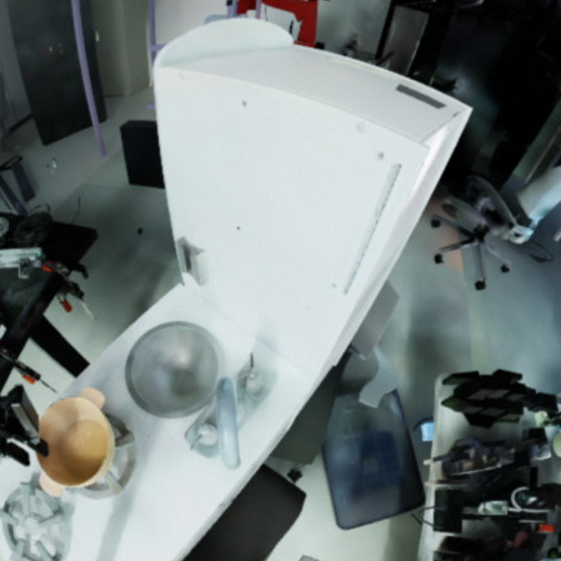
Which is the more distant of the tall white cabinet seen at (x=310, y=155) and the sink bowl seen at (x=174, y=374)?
the sink bowl
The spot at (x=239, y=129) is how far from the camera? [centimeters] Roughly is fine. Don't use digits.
twenty-seven centimetres
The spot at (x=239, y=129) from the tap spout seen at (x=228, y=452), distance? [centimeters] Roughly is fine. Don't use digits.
thirty centimetres
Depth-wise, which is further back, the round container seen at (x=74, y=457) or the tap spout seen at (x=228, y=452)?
the round container
